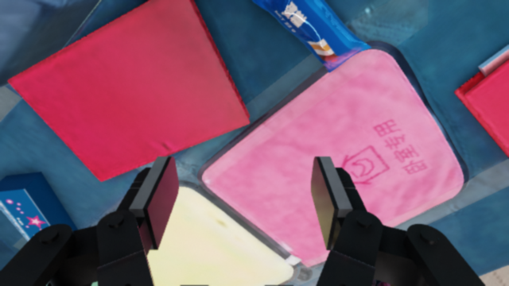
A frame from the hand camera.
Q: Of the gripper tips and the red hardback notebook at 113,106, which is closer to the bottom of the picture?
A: the gripper tips
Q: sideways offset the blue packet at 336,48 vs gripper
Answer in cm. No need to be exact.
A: right: 8 centimetres
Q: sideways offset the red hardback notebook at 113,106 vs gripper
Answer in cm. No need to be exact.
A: left: 15 centimetres
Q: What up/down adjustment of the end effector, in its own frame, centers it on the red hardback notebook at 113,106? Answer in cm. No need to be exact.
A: down: 5 centimetres
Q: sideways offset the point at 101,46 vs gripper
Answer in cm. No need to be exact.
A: left: 15 centimetres
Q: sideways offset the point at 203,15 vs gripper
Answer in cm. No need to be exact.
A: left: 5 centimetres
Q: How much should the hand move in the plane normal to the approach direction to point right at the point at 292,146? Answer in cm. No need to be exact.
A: right: 5 centimetres, then down: 11 centimetres
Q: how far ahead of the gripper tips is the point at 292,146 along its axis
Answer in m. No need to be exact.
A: about 0.20 metres
